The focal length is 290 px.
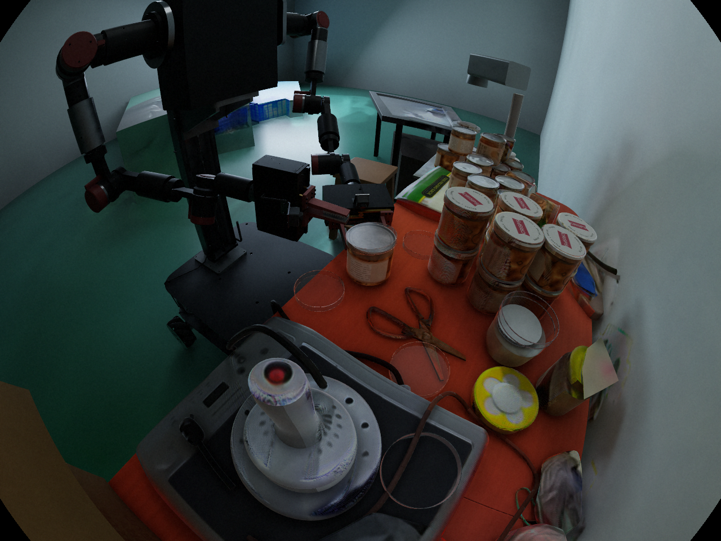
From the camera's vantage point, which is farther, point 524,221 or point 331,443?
point 524,221

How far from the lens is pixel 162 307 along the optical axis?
4.335 ft

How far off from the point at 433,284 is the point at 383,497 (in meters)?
0.381

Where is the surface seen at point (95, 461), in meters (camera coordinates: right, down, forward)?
(-1.108, 0.800, 0.676)

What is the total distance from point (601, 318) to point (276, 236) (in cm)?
124.7

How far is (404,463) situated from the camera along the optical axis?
0.255 meters

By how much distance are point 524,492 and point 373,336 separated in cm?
32.6

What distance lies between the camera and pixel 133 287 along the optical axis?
1400 millimetres

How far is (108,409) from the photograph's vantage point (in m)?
0.864

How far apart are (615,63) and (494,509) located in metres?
1.475

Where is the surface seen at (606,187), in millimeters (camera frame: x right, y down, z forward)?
(760, -256, 656)

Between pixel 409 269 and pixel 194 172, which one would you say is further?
pixel 194 172

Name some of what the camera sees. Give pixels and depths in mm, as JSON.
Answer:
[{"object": "jar", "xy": [555, 390], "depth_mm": 324}]

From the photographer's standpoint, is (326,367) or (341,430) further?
(326,367)

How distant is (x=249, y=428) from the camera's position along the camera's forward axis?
0.223m

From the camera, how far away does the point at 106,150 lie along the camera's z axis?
0.443m

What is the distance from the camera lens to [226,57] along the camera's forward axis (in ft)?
1.710

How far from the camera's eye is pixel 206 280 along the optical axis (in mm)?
1074
